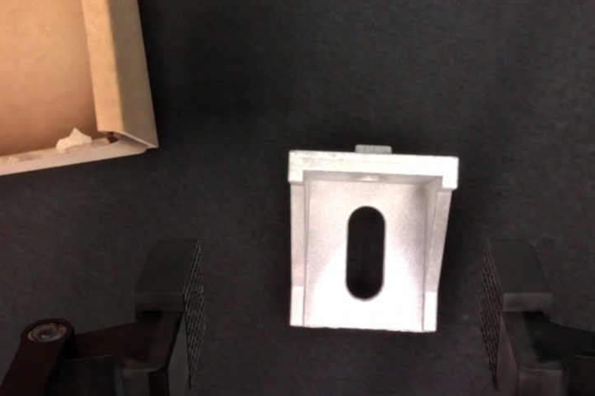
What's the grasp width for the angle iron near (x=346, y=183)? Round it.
Approx. 3 centimetres.
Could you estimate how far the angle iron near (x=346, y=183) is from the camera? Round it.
Approx. 22 centimetres.
